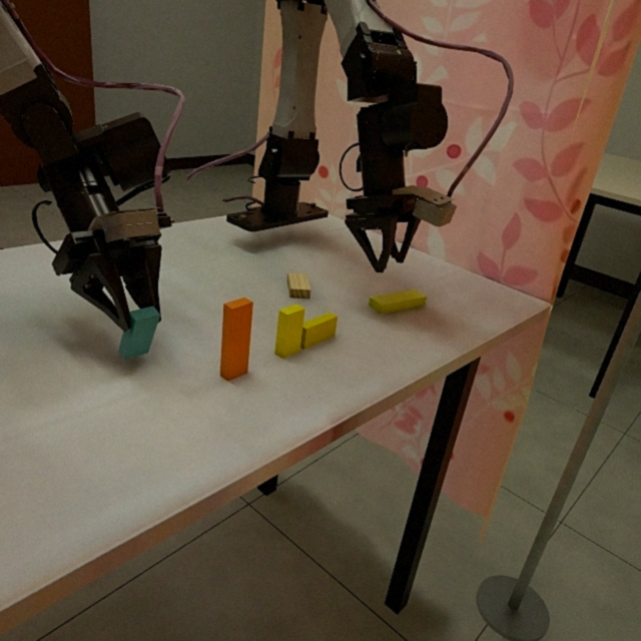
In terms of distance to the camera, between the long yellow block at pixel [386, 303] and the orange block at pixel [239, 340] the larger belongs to the long yellow block.
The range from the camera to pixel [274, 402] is 58.7 centimeters.
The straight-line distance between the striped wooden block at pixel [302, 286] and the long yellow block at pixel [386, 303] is 12.3 centimeters.
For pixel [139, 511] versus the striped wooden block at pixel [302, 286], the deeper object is the striped wooden block at pixel [302, 286].
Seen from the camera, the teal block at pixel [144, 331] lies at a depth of 59.2 centimeters.
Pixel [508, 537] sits 146.0 centimeters from the camera.
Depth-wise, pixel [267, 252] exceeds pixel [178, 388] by 38.1 centimeters.
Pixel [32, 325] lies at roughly 66.1 centimeters from the camera.
